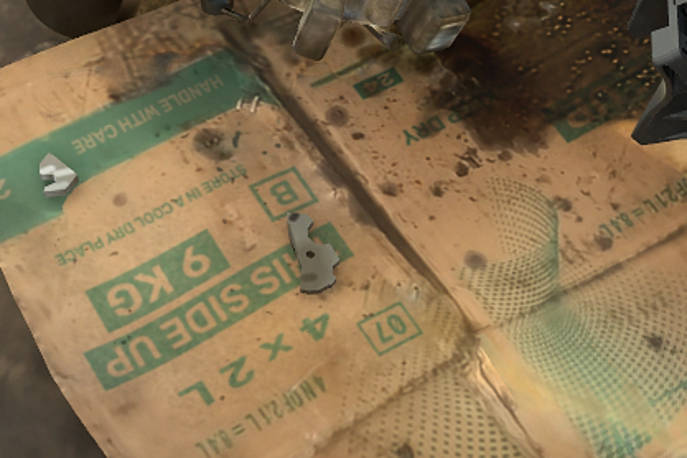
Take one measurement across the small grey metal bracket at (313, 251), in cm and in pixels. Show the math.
Physical size ≈ 2.7 cm
Endpoints: (295, 255), (332, 247)
Apparent size = sqrt((332 - 295)^2 + (255 - 247)^2) = 38 px
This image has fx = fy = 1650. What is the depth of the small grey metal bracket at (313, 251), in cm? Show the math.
Distance = focal length * physical size / apparent size = 1650 * 2.7 / 38 = 117.2 cm
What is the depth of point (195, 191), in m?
1.160
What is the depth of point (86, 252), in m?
1.126
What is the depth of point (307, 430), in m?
1.067
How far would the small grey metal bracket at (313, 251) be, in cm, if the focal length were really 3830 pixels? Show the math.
Distance = focal length * physical size / apparent size = 3830 * 2.7 / 38 = 272.1 cm
